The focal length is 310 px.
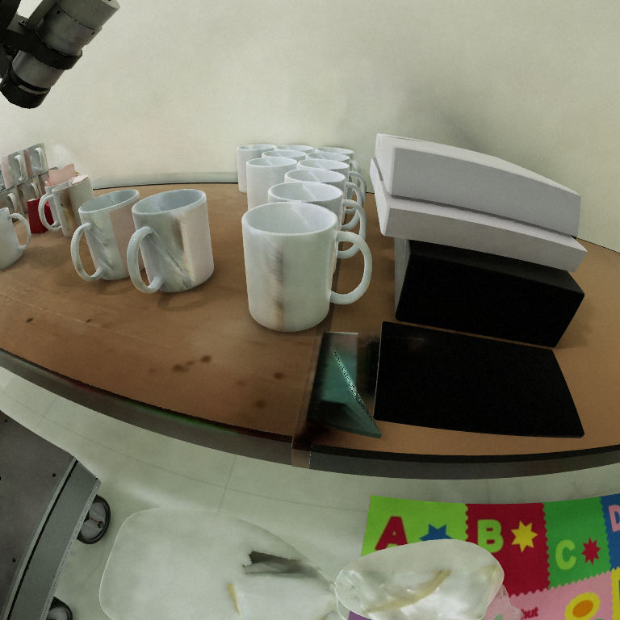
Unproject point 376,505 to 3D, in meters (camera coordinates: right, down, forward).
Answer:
(0.186, 0.547, 0.747)

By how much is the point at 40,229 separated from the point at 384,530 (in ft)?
3.669

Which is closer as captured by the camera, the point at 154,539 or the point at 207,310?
the point at 207,310

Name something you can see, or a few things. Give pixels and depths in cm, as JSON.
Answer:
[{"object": "flat rectangular box", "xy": [529, 198], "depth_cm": 24.2}, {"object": "mug", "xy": [283, 296], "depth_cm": 26.3}]

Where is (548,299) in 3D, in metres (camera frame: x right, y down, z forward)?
(0.236, -0.011, 0.248)

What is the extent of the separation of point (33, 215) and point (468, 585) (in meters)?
1.288

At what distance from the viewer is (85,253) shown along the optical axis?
412mm

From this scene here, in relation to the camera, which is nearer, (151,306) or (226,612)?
(151,306)

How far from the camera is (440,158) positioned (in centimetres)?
24.8

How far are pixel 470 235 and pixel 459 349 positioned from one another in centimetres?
10.6

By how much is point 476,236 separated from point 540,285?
0.083m

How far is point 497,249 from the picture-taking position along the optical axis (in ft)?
0.821

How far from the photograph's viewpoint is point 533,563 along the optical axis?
1.744 feet

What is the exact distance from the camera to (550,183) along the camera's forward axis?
239mm

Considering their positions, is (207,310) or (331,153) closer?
(207,310)

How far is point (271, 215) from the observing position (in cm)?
29.3

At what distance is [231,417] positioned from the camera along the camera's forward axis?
0.700 ft

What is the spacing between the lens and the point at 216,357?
260 millimetres
